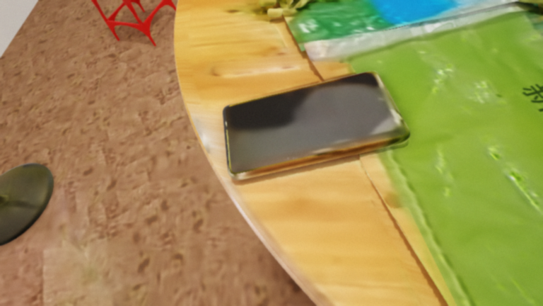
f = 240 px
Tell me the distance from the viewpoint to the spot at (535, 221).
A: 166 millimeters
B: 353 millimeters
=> A: 166 millimeters
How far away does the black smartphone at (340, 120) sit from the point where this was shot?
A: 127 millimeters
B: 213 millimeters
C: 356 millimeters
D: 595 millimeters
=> B: 213 millimeters
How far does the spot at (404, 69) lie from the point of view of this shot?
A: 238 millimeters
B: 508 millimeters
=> A: 238 millimeters
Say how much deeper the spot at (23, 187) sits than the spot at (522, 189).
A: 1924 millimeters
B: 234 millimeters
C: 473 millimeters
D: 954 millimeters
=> D: 954 millimeters
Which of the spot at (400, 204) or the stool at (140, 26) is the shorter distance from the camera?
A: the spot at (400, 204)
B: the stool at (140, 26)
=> A: the spot at (400, 204)
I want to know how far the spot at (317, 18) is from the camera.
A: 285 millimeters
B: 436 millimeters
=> A: 285 millimeters
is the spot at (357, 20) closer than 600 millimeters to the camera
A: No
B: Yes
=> B: Yes
